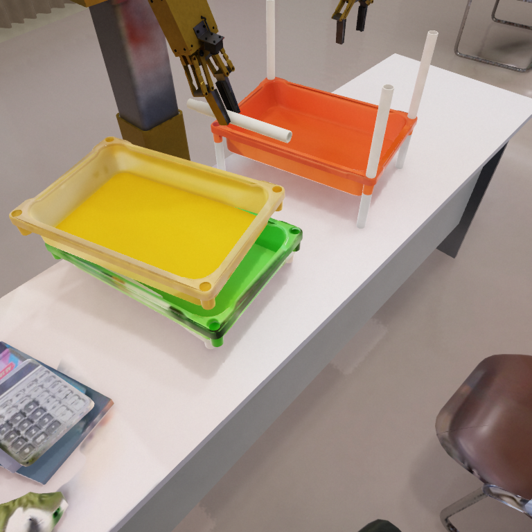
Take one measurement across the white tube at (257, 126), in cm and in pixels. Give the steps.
Physical span ≈ 12.7 cm
Edges: (229, 117), (291, 137)
Span in pixels = sqrt((291 - 229)^2 + (137 - 117)^2) = 65 px
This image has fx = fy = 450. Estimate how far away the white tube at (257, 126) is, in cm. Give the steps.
Distance = focal length * physical span / span in pixels = 450 * 12.7 / 65 = 87.9 cm
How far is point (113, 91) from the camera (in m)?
1.368
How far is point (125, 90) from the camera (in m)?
1.320
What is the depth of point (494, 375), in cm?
117.2
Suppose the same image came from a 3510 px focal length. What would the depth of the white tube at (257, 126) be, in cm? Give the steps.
Distance = focal length * physical span / span in pixels = 3510 * 12.7 / 65 = 685.8 cm
